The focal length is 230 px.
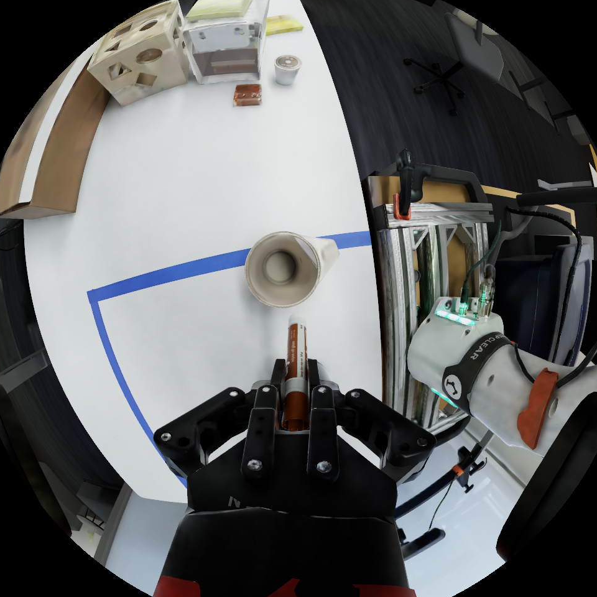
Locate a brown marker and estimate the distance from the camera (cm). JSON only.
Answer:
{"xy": [295, 358], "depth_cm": 17.1}

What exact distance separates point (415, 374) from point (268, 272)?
29.6 centimetres

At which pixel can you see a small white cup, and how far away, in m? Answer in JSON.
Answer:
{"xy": [283, 75], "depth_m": 0.250}

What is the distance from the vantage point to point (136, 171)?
0.910 feet

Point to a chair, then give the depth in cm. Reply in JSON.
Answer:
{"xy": [453, 113], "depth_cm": 97.4}

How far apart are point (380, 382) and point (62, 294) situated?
678 mm

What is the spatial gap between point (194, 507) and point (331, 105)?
48.8 cm

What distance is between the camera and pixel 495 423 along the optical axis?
0.529 ft

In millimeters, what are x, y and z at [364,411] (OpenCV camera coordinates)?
(35, 60, 107)

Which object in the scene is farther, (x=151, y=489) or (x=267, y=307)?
(x=151, y=489)

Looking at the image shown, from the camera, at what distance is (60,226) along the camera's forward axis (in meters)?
0.264

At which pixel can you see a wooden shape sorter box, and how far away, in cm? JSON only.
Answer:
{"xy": [178, 73], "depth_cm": 21.7}

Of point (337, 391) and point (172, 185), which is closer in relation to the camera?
point (337, 391)

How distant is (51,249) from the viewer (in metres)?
0.268

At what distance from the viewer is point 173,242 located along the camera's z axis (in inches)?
12.29

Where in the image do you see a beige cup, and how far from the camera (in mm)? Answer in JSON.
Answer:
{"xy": [288, 263], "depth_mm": 337}

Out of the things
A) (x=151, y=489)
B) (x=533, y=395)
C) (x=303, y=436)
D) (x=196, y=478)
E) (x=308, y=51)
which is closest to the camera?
(x=196, y=478)

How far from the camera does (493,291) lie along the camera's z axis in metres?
0.280

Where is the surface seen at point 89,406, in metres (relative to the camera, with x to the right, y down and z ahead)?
(-0.502, 0.255, 0.338)

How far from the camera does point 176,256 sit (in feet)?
1.040

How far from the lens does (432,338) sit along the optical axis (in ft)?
1.006

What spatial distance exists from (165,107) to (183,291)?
1.124 feet
